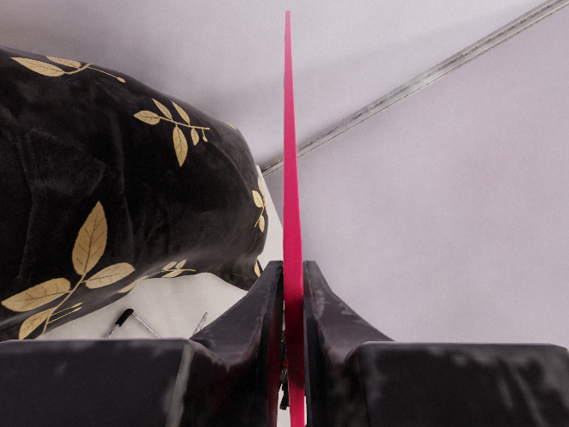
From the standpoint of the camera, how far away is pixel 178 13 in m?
0.548

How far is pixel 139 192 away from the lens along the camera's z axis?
48.0cm

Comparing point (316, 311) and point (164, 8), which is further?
point (164, 8)

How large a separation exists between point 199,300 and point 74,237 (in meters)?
0.376

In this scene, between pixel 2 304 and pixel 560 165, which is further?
pixel 560 165

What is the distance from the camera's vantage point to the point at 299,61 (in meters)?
0.764

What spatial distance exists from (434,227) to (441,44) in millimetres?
462

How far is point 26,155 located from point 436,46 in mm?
883

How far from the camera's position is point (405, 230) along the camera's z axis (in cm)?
105.8

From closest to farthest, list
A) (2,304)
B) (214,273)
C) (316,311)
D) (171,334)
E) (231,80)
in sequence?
(316,311) → (2,304) → (171,334) → (231,80) → (214,273)

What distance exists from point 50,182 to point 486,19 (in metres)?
0.947

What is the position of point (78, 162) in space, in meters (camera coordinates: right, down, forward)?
(-0.223, -0.055, 0.419)

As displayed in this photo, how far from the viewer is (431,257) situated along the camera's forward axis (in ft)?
3.362

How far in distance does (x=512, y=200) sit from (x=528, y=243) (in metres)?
0.114

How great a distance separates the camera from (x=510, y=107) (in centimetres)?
93.6

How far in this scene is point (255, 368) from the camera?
0.078 meters

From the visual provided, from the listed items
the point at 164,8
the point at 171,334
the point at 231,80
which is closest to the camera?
the point at 164,8

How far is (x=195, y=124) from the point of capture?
1.996 feet

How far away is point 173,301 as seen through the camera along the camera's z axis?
69.7 cm

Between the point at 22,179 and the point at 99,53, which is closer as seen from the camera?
the point at 22,179

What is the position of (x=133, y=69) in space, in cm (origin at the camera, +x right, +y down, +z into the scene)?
(-24.3, -23.3, 62.2)

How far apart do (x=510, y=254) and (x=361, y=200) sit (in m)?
0.412

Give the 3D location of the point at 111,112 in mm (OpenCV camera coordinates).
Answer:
(-211, -123, 472)
